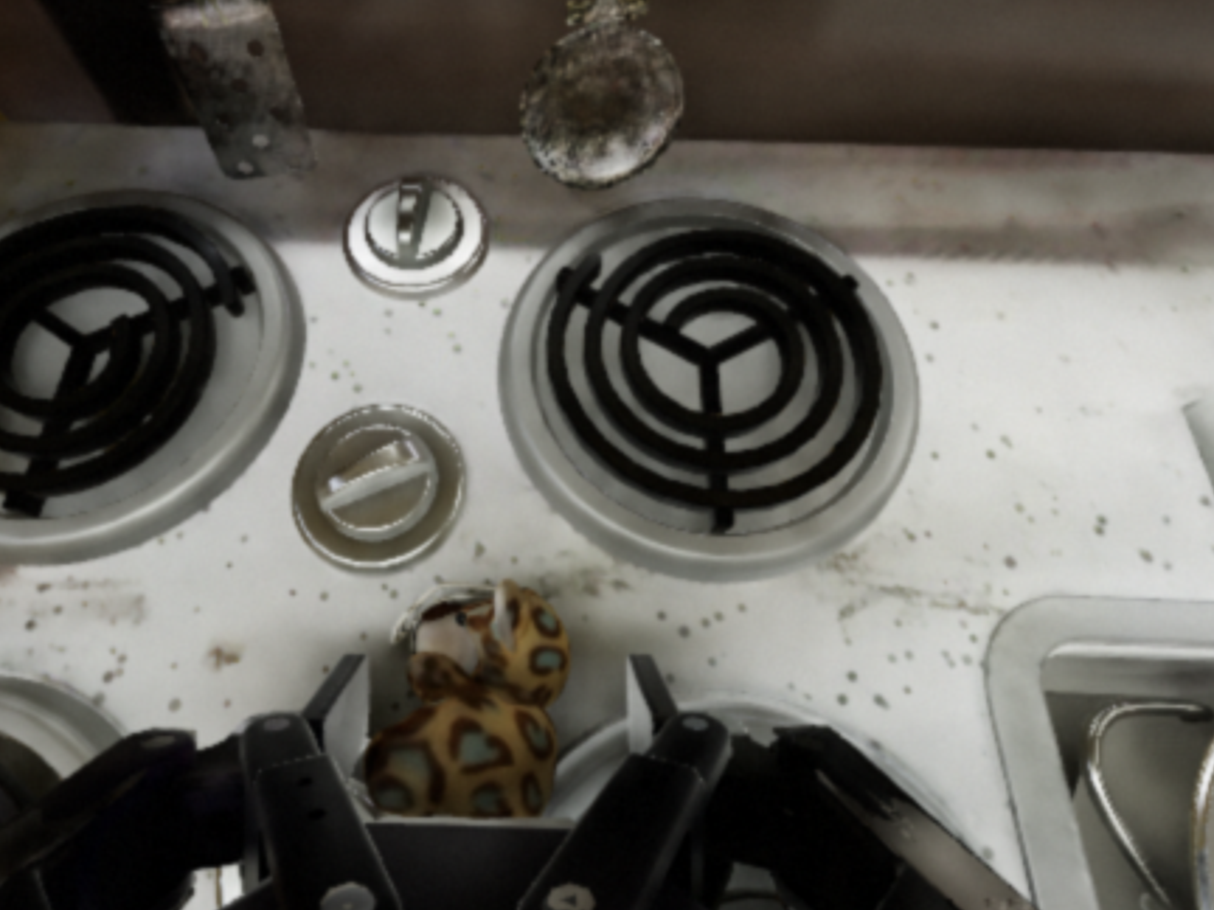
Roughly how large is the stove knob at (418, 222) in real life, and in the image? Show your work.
Real size ≈ 3.5 cm
Edge pixels: (381, 260), (448, 193)
Size in the image = √((448 - 381)² + (260 - 193)²) = 95 px
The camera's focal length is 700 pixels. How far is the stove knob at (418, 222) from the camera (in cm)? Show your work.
Distance from the camera = focal length × real size / size in the image = 700 × 3.5 / 95 = 25.8 cm
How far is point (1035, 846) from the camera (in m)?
0.172
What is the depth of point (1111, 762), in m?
0.221
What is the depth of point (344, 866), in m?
0.084
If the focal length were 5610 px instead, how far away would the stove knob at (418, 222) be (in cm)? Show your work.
Distance from the camera = focal length × real size / size in the image = 5610 × 3.5 / 95 = 206.7 cm
